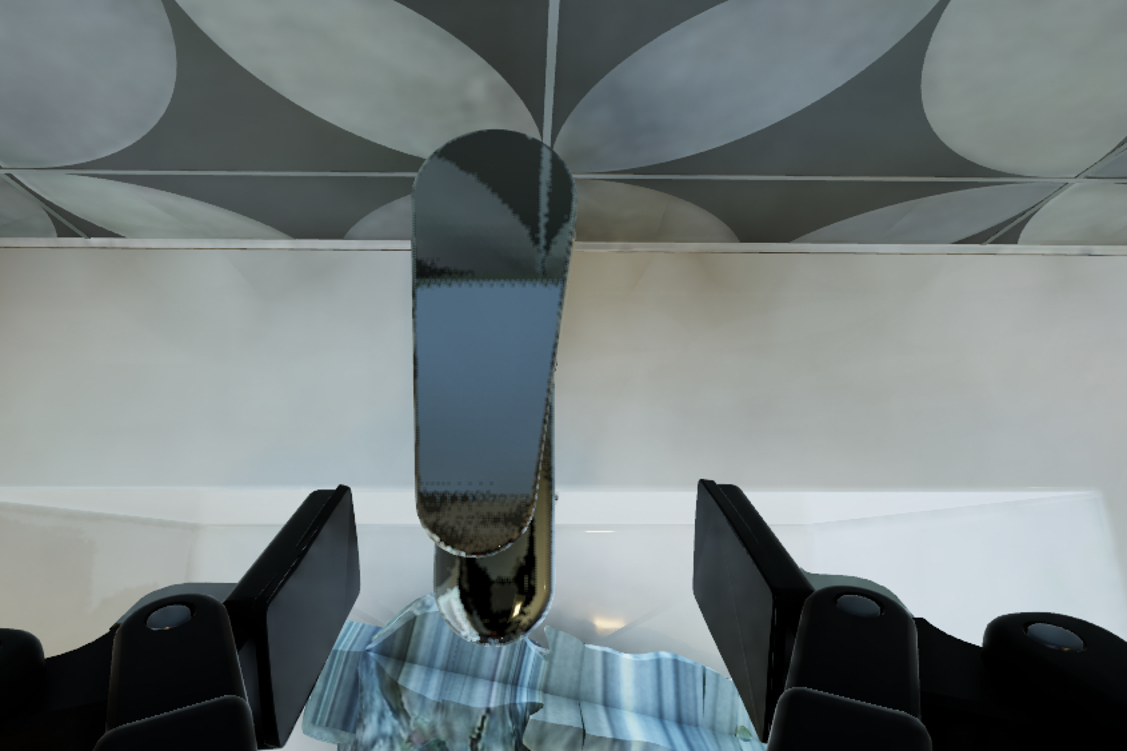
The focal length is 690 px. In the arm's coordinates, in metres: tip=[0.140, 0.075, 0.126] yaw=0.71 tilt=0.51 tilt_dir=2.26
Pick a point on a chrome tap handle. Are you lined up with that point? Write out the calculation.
Chrome tap handle: pixel (474, 282)
Going straight down, the gripper lands at: (525, 540)
Gap right in the image ≈ -0.015 m
Gap up in the image ≈ 0.064 m
Image right, in the arm's axes = (cos(yaw), sin(yaw)) = (cos(0.71), sin(0.71)) = (0.758, 0.652)
Image up, in the arm's axes = (-sin(yaw), cos(yaw)) = (-0.652, 0.758)
Move = gap right × image right + gap up × image up = -0.015 × (0.758, 0.652) + 0.064 × (-0.652, 0.758) = (-0.053, 0.039) m
Goal = tip + move = (0.140, 0.075) + (-0.053, 0.039) = (0.087, 0.114) m
Distance to move = √((-0.053)² + 0.039²) = 0.066 m
Lined up (within 0.02 m)? 0.066 ≥ 0.02, so no
